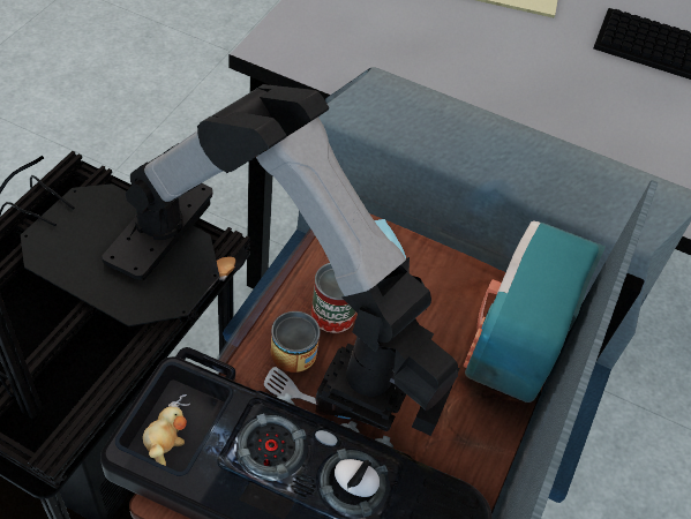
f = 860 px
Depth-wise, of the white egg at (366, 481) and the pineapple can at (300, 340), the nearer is the white egg.
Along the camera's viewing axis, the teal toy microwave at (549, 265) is 113.8 centimeters out.
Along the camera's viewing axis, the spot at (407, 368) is 95.3 centimeters out.
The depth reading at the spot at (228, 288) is 141.0 centimeters.
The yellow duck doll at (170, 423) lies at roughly 105.9 centimeters from the camera.
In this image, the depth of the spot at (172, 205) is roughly 120.6 centimeters.
